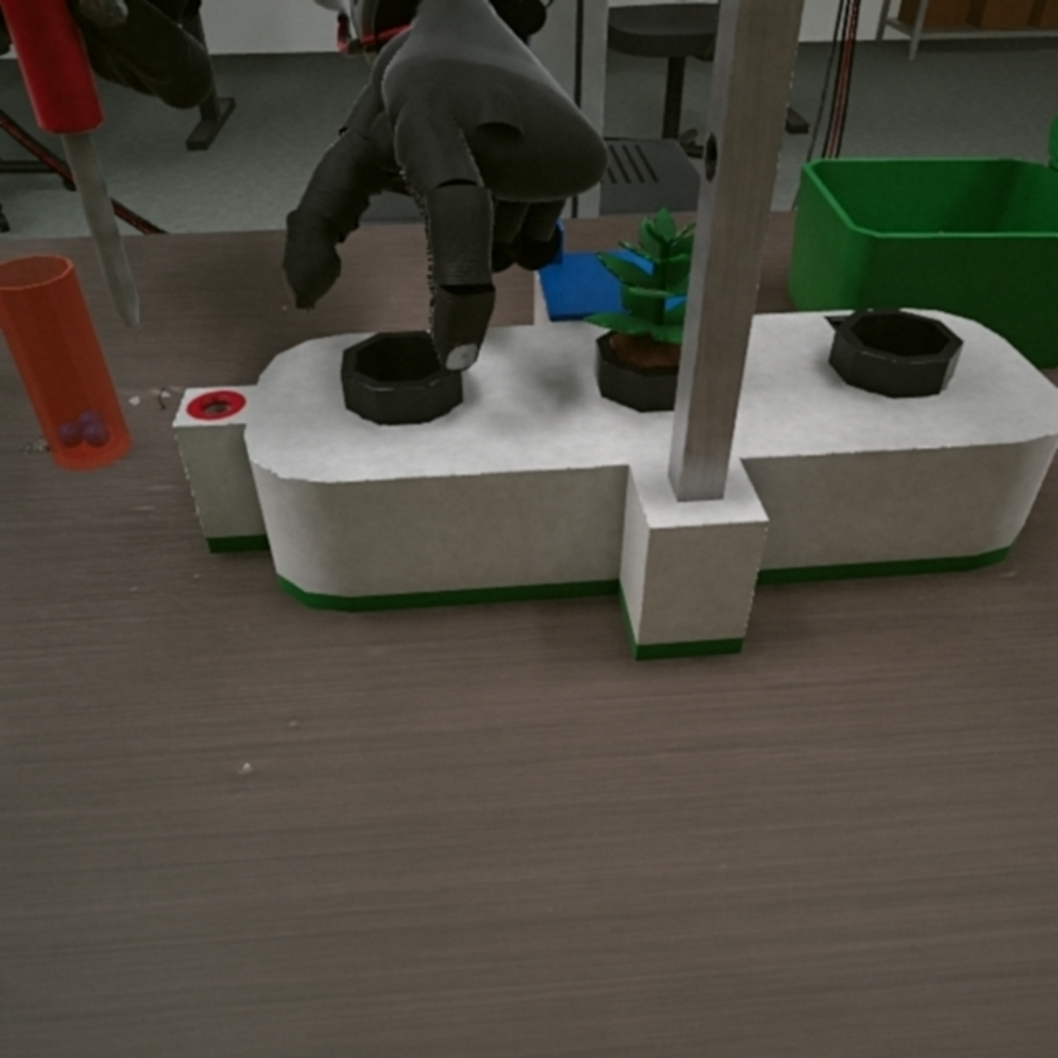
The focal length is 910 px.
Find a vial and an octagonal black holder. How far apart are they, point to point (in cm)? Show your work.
Vial: pixel (76, 364), depth ≈ 40.4 cm
Octagonal black holder: pixel (905, 338), depth ≈ 38.3 cm
Offset in the image plane ≈ 35.9 cm
Depth offset = 40.4 - 38.3 = 2.1 cm
Straight-line distance = √(offset in the image plane² + depth offset²) = √(35.9² + 2.1²) = 36.0 cm
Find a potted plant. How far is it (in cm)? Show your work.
Pixel: (632, 352)
Edges: (624, 406), (645, 216)
Apparent span = √((645 - 624)² + (406 - 216)²) = 191 px
Actual span ≈ 7.1 cm
Depth = focal length · actual span / apparent span = 910 · 7.1 / 191 = 33.8 cm
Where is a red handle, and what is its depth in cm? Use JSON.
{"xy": [58, 85], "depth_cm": 27.3}
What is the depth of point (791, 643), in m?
0.344
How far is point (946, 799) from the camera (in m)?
0.291
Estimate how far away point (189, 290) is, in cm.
59.2
